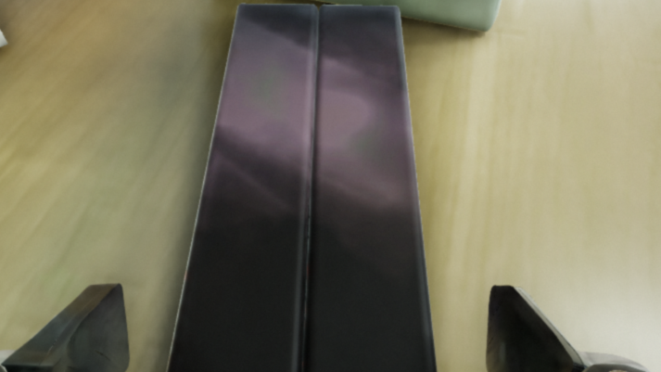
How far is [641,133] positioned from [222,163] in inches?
5.80

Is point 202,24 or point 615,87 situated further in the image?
point 202,24

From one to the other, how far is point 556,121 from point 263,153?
108mm

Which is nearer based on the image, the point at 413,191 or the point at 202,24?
the point at 413,191

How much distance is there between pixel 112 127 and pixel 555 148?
0.519 feet

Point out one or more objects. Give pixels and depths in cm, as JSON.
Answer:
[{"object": "dark block", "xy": [323, 261], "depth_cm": 14.8}]

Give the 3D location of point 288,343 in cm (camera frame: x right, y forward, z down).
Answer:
(-1.0, 13.4, 3.8)

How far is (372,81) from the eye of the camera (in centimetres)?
19.1

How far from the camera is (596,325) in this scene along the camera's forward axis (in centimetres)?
15.3

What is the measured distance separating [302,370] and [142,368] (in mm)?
46

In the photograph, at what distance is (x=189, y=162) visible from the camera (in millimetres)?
192

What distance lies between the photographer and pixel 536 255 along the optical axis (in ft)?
0.547

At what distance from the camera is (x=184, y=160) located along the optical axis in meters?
0.192

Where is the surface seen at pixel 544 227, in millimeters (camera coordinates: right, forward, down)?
(67, 173, 13)

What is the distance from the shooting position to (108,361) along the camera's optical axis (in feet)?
0.391

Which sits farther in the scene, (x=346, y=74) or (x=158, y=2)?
(x=158, y=2)

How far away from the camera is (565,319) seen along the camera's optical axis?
154 millimetres

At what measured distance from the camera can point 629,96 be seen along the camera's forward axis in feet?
0.685
